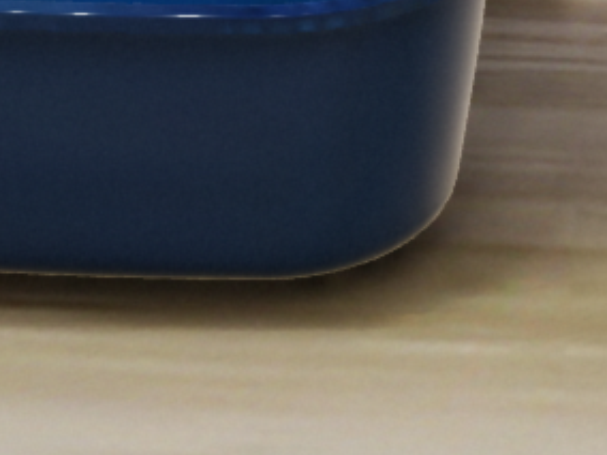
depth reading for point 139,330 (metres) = 0.54
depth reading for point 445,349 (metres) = 0.54
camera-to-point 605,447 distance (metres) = 0.51
